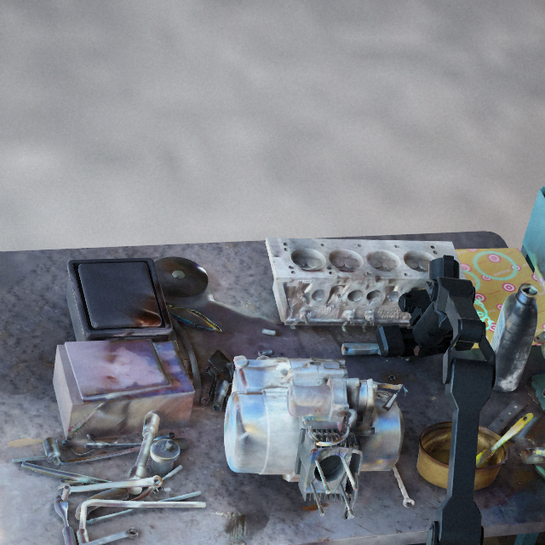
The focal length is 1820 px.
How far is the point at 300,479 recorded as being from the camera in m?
3.081

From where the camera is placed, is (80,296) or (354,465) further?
(80,296)

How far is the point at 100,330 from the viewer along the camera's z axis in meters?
3.287

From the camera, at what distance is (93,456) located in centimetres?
314.4

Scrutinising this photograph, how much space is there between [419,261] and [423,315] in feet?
0.744

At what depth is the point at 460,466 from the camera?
9.888 feet

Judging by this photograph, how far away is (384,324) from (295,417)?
38.3 cm

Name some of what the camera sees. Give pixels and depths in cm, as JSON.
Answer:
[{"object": "metal bottle", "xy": [518, 306], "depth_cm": 336.5}, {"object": "bulky engine component", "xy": [268, 411], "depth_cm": 307.6}, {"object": "bent socket wrench", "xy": [117, 503], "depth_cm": 305.0}]

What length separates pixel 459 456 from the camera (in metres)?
3.016

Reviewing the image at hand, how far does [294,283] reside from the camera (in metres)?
3.461

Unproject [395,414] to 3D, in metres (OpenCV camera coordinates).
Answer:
(0.211, 0.244, 3.129)

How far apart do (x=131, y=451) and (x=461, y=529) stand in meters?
0.595

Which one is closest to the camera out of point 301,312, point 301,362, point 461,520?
point 461,520

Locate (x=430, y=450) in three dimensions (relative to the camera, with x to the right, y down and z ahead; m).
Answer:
(0.286, 0.323, 3.295)

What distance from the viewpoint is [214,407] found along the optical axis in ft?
10.827

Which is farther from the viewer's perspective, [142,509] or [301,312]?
[301,312]

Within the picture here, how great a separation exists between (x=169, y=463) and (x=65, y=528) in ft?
0.775

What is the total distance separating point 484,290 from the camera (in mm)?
3695
